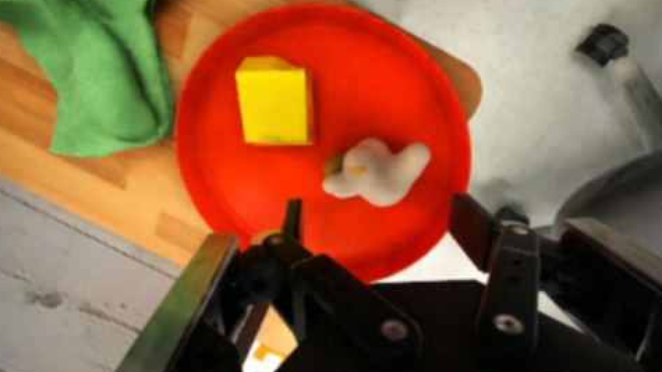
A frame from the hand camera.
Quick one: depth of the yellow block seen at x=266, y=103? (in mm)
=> Around 191 mm
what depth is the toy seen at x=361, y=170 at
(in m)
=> Around 0.181 m
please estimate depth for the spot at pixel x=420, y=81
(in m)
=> Around 0.190 m
